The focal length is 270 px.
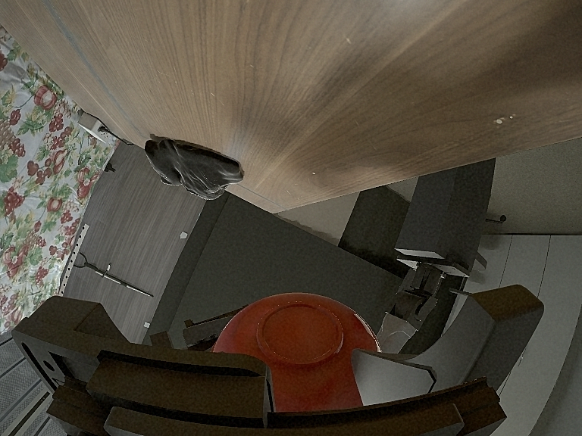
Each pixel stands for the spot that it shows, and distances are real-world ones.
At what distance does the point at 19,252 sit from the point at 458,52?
109.4cm

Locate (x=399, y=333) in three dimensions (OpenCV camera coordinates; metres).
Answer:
(0.224, 0.238, 0.496)

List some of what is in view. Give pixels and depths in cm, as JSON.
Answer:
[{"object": "white power strip box", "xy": [92, 121], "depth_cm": 65.4}, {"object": "black crumpled cloth", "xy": [210, 168], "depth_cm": 50.9}]

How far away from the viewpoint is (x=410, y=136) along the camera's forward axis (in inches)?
7.75

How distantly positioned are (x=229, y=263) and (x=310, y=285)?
0.64 m

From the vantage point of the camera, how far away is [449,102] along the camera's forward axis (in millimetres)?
140

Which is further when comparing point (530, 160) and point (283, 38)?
point (530, 160)

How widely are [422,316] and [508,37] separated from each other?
547 millimetres

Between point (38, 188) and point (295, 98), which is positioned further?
point (38, 188)

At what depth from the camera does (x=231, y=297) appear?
6.343ft

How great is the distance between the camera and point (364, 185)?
1.114 ft

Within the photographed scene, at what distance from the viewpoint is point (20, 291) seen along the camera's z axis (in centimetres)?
61.3

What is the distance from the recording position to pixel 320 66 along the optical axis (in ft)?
0.55

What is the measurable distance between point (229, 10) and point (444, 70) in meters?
0.14

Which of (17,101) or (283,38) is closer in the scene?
(283,38)

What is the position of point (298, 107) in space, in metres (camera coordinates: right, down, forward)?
(0.007, -0.100, 0.232)

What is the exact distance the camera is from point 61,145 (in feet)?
2.05

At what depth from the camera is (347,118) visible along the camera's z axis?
0.22 m
